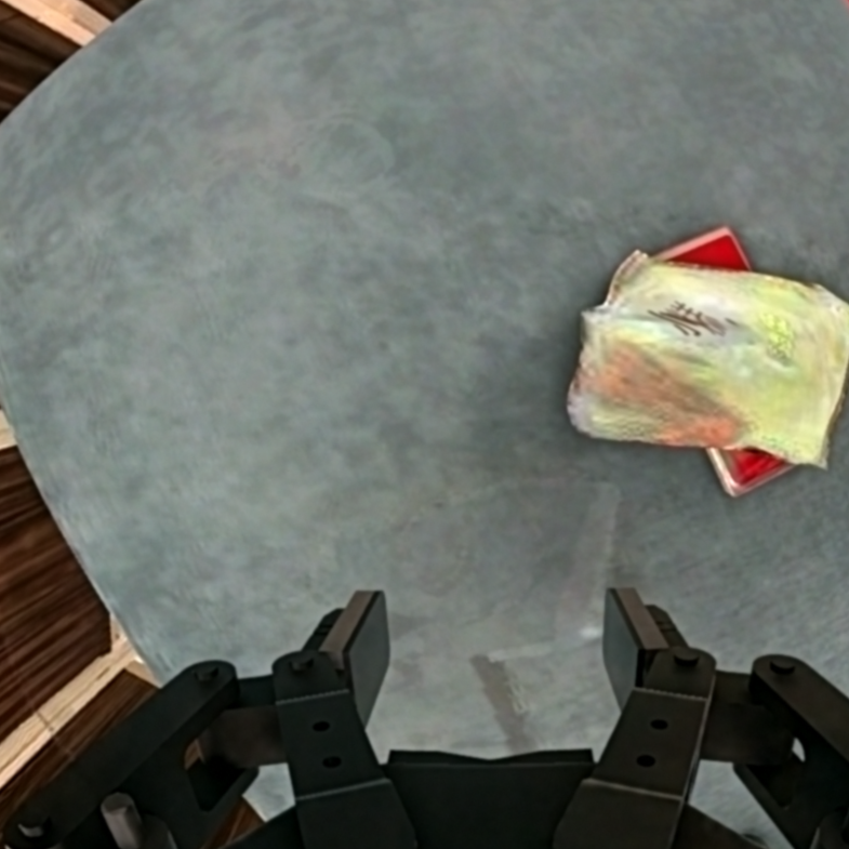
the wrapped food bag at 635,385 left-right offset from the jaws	right by 7.2cm
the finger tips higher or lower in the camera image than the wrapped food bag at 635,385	lower
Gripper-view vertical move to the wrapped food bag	up
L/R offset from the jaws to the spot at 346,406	left by 9.2cm
